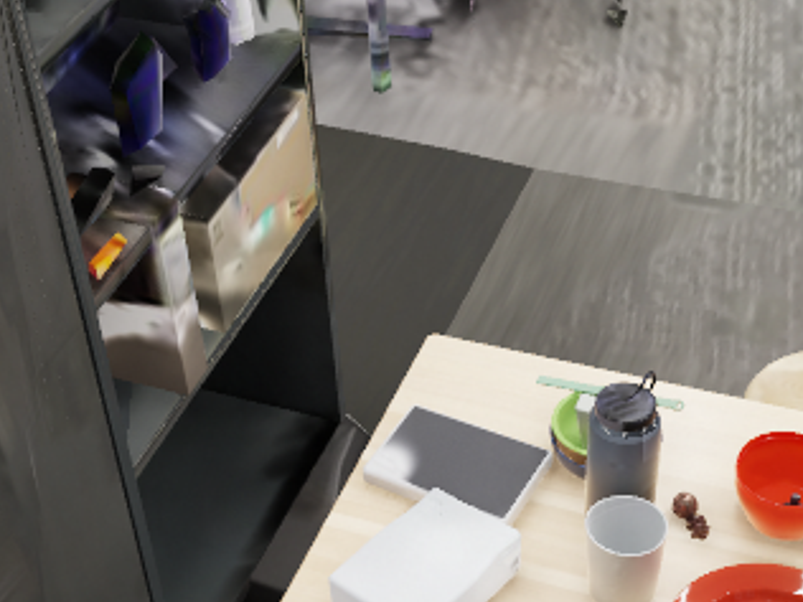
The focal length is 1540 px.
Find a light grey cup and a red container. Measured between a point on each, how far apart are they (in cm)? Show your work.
Light grey cup: pixel (621, 547), depth ≈ 196.1 cm
Red container: pixel (786, 468), depth ≈ 204.6 cm
Difference across the image ≈ 25.5 cm
Depth difference = 204.6 - 196.1 = 8.5 cm
Total distance = √(difference across the image² + depth difference²) = √(25.5² + 8.5²) = 26.9 cm
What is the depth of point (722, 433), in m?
2.136
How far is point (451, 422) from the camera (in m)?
2.160
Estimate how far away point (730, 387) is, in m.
3.619
